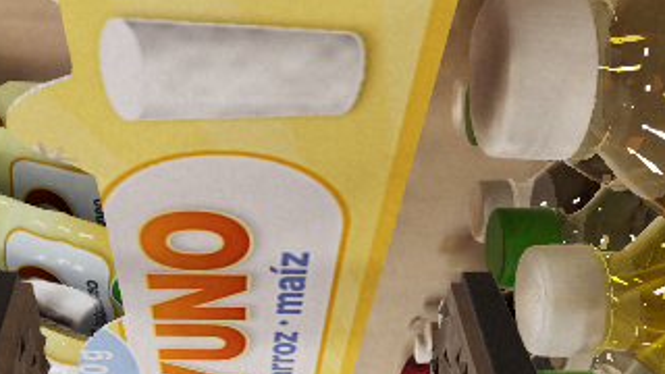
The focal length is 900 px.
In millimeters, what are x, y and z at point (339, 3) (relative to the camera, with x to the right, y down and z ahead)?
(1, -18, 90)

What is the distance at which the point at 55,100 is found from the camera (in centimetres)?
9.9

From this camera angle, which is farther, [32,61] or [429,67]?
[32,61]

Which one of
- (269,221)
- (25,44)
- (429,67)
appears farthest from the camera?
(25,44)

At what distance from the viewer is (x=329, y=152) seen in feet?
0.360

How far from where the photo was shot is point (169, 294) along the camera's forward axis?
0.450 feet

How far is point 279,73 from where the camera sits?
0.320 feet

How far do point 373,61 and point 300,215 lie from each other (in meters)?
0.030

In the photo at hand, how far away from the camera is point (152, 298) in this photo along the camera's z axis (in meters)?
0.138

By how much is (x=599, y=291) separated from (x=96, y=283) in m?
0.138

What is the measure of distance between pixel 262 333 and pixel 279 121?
0.056 meters

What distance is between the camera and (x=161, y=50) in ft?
0.307

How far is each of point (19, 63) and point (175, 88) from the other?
21.7 centimetres

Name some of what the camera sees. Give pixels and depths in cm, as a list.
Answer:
- long yellow packaging (217,185): 11.4 cm

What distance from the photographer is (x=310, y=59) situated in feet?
0.315

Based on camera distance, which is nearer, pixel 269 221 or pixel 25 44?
pixel 269 221

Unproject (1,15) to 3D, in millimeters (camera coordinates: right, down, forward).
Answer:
(-105, -55, 277)

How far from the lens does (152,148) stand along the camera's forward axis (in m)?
0.107
